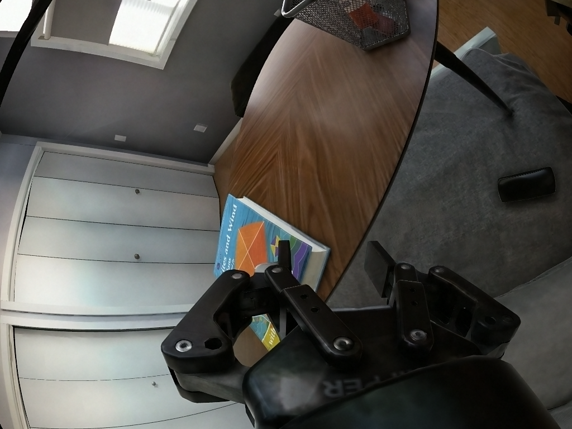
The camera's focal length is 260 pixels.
Pixel (409, 332) and the wooden side table at (303, 148): how much farther off is the second one? No need to be exact.
=> 26 centimetres.
Find the distance between the mesh box at (400, 14) and the camera. No need to be exact.
=> 18 centimetres.
In terms of distance to the camera, which is greater: pixel (286, 272) or the black case at (531, 186)?
=> The black case at (531, 186).
From where this photo was taken, how far away is pixel (471, 221)? No need to be exact.
=> 55 centimetres.
Is pixel (333, 357) more in the foreground than pixel (469, 117)? Write 1 for yes and 0 for no.
=> 1
